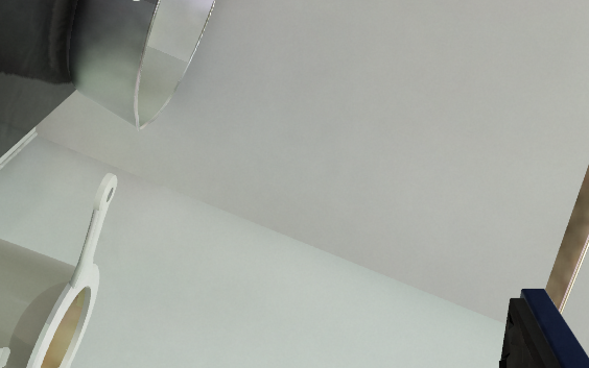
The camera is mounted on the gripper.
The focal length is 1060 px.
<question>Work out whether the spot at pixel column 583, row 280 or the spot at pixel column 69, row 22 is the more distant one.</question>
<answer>spot at pixel column 583, row 280</answer>
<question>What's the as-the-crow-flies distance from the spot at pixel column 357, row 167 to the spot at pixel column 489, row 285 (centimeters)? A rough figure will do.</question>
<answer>20</answer>
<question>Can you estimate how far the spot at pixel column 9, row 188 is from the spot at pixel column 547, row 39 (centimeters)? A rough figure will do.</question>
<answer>60</answer>
